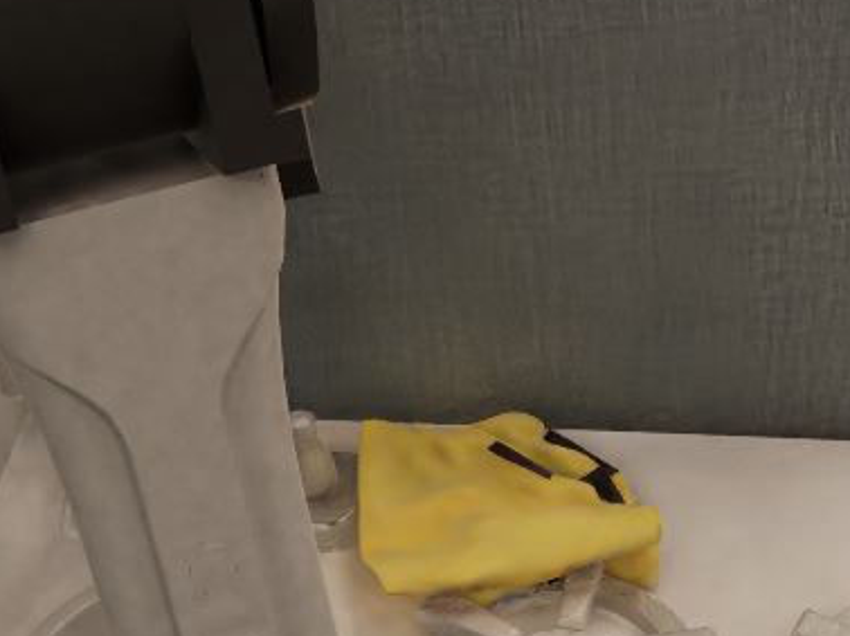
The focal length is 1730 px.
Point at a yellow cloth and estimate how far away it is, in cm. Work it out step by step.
Position in the image: (502, 527)
Opposite edges: (360, 517), (636, 500)
Span in the image = sqrt((636 - 360)^2 + (517 - 500)^2) = 277 px
True span: about 13.7 cm
Depth = focal length * true span / span in the image = 1730 * 13.7 / 277 = 85.6 cm
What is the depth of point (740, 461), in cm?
88.3
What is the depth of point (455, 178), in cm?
80.7
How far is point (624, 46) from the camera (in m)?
0.744
